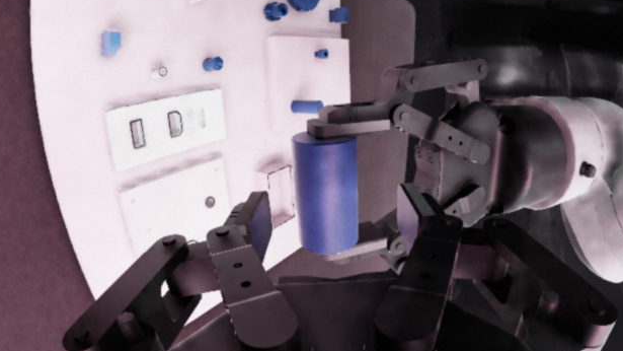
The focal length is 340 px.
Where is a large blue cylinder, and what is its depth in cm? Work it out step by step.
Location: (334, 168)
Edges: (294, 193), (357, 192)
Size in pixels = sqrt((357 - 294)^2 + (193 - 192)^2) = 63 px
Real size: about 3.1 cm
Distance from the camera = focal length * real size / size in pixels = 340 * 3.1 / 63 = 16.7 cm
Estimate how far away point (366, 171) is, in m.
0.591
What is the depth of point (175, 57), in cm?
25.3
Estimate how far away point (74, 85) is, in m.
0.183
